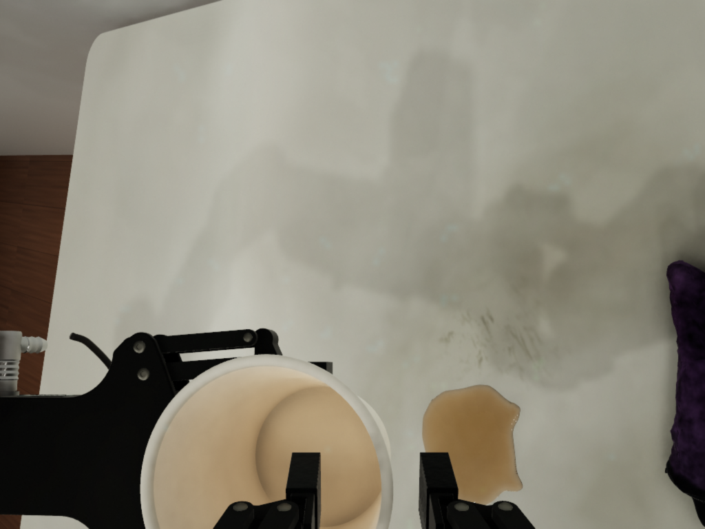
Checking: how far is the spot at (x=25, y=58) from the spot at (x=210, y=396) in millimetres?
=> Straight line: 1075 mm.
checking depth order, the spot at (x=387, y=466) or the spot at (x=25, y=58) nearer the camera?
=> The spot at (x=387, y=466), by the look of it.
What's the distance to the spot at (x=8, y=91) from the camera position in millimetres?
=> Roughly 1454 mm.
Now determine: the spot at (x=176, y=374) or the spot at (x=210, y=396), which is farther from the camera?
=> The spot at (x=176, y=374) is deeper.
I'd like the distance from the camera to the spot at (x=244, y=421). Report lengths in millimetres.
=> The spot at (x=244, y=421) sits about 258 mm away.
